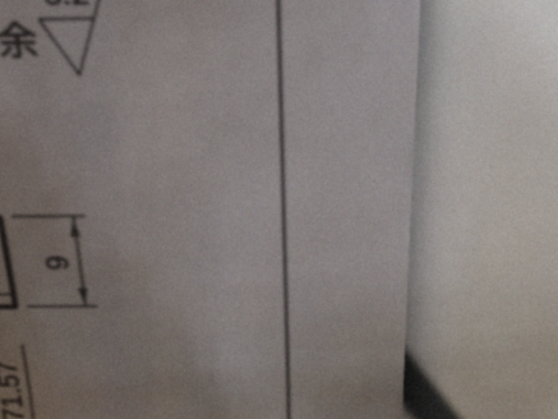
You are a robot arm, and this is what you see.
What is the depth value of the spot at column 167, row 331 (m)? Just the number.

0.091

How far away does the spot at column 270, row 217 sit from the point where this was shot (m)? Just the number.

0.085

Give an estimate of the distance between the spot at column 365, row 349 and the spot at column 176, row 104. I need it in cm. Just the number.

2.8

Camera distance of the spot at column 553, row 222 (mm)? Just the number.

89

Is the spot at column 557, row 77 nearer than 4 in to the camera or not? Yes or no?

yes

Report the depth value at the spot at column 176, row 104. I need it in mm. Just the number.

80

